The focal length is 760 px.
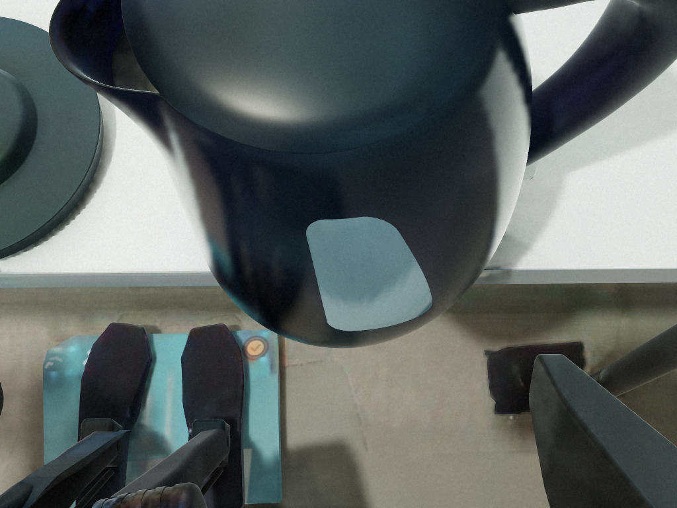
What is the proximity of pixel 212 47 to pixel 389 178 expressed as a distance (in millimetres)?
63

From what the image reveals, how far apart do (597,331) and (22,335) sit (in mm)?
887

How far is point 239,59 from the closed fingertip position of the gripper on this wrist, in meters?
0.112

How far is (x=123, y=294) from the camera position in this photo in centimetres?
118.4

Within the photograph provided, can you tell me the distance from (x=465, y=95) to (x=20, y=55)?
31.0 cm

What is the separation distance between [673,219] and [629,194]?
0.027 m

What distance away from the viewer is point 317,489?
1091 mm

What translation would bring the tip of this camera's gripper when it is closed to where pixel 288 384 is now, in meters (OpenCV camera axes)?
(-0.063, 0.176, 1.015)

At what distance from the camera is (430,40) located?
0.690 feet

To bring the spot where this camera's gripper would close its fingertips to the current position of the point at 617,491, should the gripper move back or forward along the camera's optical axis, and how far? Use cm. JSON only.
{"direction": "back", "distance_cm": 3.2}

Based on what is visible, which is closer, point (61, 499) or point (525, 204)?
point (525, 204)

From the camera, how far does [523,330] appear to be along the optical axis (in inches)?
46.03

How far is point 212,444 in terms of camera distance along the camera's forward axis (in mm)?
931

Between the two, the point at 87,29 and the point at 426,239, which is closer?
the point at 87,29

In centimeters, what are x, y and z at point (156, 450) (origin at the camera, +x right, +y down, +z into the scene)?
(-25.7, 27.7, 106.8)

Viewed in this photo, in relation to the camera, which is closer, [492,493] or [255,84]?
[255,84]

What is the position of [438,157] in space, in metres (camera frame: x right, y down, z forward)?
(0.030, -0.029, 0.227)

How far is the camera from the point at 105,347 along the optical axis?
3.572 feet

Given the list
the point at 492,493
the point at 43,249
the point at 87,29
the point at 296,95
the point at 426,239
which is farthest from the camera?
the point at 492,493

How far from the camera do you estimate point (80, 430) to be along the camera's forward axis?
1.039 meters

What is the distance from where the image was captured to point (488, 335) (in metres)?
1.166

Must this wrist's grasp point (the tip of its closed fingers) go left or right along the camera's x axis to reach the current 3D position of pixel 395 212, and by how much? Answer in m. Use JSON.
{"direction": "right", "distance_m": 0.030}

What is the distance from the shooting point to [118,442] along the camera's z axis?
99.9 cm

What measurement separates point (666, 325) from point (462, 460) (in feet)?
1.263

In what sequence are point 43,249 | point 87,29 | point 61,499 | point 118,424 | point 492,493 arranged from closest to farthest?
point 87,29 < point 43,249 < point 61,499 < point 118,424 < point 492,493

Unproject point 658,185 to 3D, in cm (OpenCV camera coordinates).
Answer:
(17.9, -3.8, 42.4)

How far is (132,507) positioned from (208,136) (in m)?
0.434
